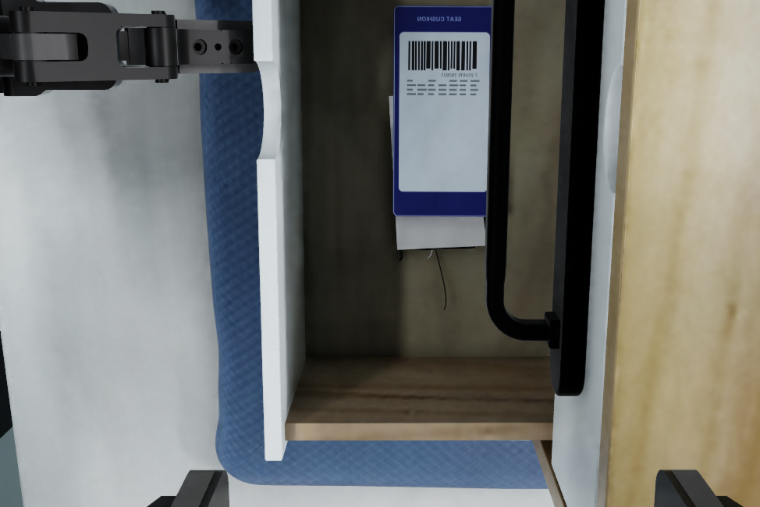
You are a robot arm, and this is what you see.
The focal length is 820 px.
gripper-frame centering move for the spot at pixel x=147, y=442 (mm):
172 to the left, 154 down
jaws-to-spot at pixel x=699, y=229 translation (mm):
83 to the right, 38 up, 90 forward
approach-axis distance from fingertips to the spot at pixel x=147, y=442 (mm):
341
